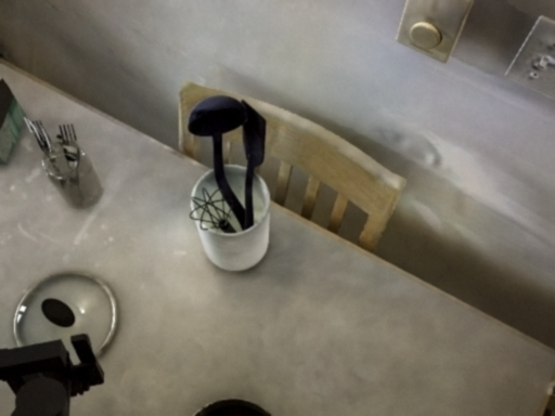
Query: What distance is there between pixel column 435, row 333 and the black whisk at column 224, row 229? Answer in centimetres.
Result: 40.0
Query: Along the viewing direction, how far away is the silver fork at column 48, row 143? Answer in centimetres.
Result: 107.3
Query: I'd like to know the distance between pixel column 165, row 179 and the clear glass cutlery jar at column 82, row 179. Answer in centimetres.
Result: 16.7
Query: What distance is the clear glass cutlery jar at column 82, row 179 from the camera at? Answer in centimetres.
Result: 110.1
